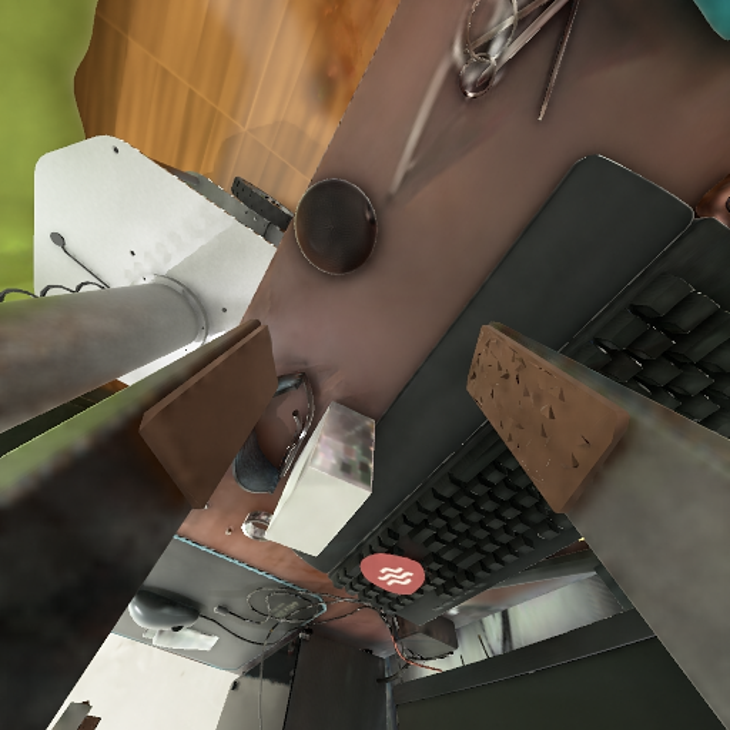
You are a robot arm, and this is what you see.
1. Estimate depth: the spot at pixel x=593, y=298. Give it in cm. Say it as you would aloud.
Fifteen centimetres
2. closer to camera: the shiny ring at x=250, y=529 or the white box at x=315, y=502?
The white box
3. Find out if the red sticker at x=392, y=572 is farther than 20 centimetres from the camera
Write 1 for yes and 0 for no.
1
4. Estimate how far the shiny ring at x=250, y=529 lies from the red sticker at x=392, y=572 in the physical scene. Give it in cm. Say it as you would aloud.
Nineteen centimetres
